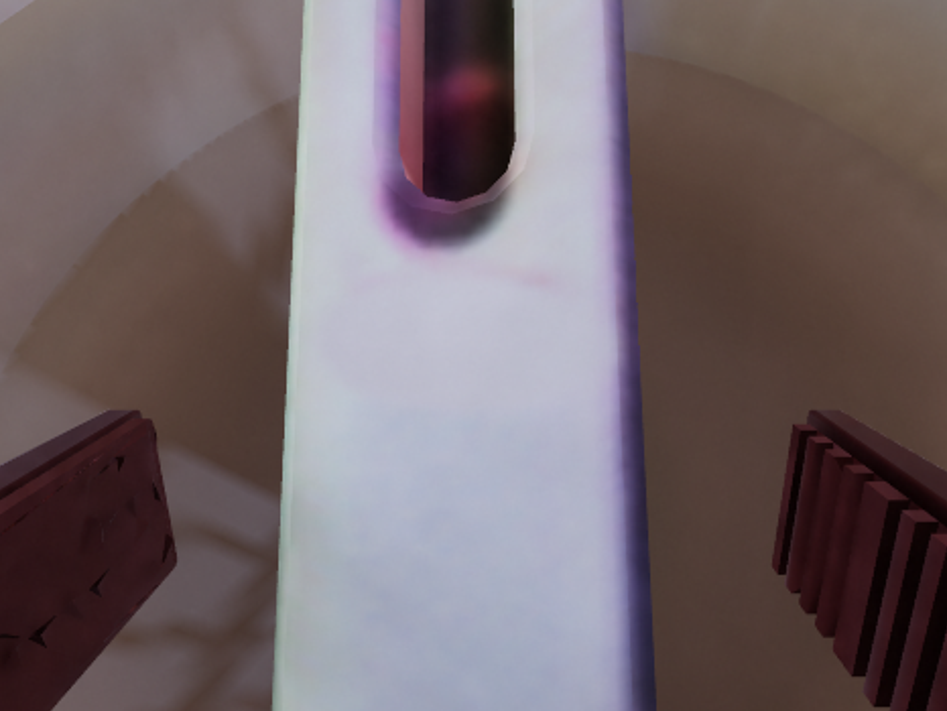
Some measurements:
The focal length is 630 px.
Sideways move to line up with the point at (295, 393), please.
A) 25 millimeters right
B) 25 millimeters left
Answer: B)
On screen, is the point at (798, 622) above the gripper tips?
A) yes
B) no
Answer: B)
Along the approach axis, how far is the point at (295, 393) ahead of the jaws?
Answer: 9 millimeters
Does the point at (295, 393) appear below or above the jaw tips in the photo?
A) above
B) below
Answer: A)
